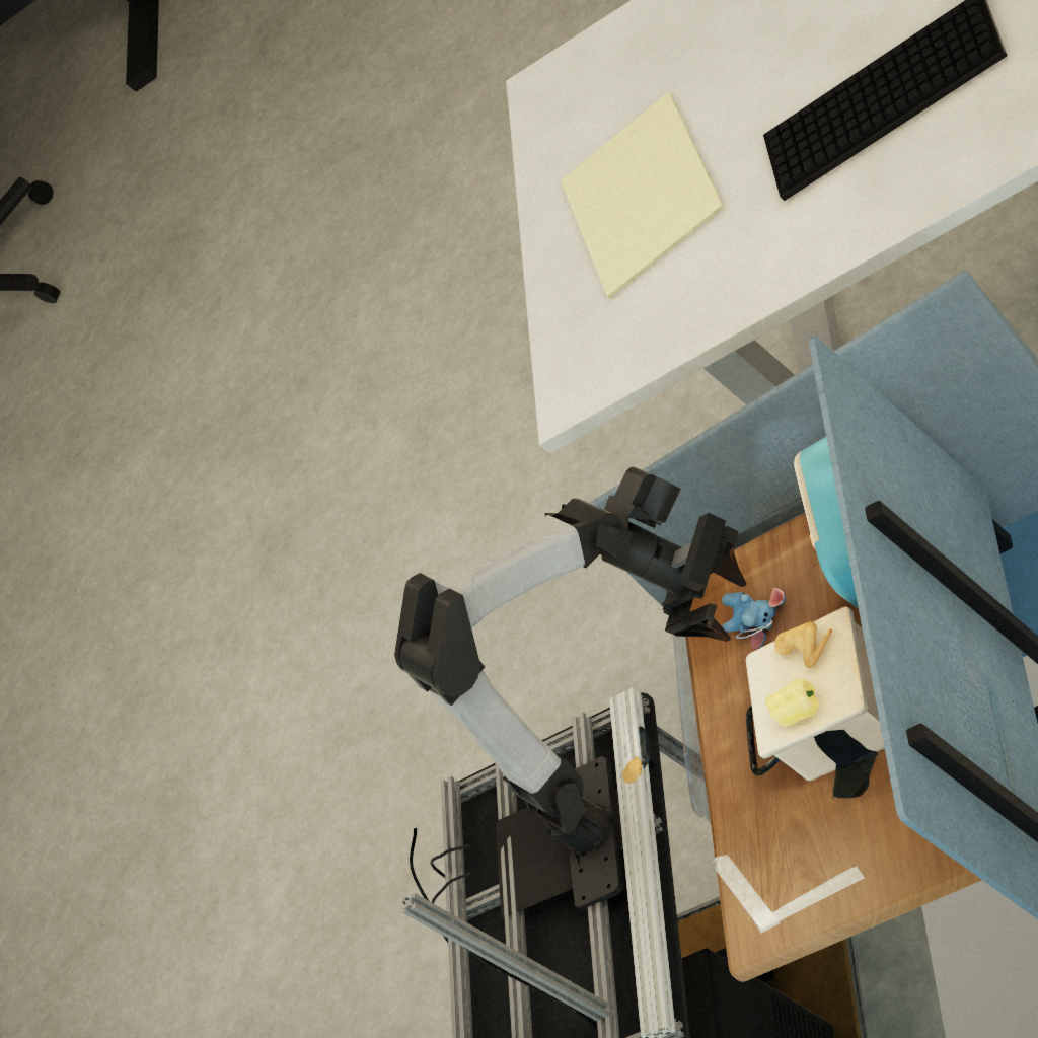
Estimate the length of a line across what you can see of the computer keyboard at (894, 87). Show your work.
Real span ~ 35.7 cm
Endpoints: (772, 167), (995, 22)
Span in pixels = sqrt((995 - 772)**2 + (167 - 22)**2) = 266 px
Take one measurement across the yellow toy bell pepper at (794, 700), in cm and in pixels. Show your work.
Real span ~ 5.8 cm
Endpoints: (769, 712), (814, 692)
Span in pixels = sqrt((814 - 769)**2 + (712 - 692)**2) = 49 px
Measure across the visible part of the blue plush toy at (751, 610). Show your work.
Real span ~ 7.0 cm
Endpoints: (722, 596), (772, 621)
Span in pixels = sqrt((772 - 722)**2 + (621 - 596)**2) = 56 px
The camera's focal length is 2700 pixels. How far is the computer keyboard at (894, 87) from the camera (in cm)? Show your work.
Depth = focal length * real span / span in pixels = 2700 * 35.7 / 266 = 362.4 cm
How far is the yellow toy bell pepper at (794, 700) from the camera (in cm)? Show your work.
Depth = focal length * real span / span in pixels = 2700 * 5.8 / 49 = 319.6 cm
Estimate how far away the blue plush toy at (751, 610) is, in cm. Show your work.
Depth = focal length * real span / span in pixels = 2700 * 7.0 / 56 = 337.5 cm
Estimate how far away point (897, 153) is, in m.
3.581
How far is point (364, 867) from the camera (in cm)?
468.7
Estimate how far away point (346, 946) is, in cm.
462.3
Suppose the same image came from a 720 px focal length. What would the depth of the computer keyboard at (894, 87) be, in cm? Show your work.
Depth = focal length * real span / span in pixels = 720 * 35.7 / 266 = 96.6 cm
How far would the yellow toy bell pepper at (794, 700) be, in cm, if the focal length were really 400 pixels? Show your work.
Depth = focal length * real span / span in pixels = 400 * 5.8 / 49 = 47.3 cm
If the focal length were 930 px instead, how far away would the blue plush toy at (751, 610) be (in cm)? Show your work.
Depth = focal length * real span / span in pixels = 930 * 7.0 / 56 = 116.2 cm
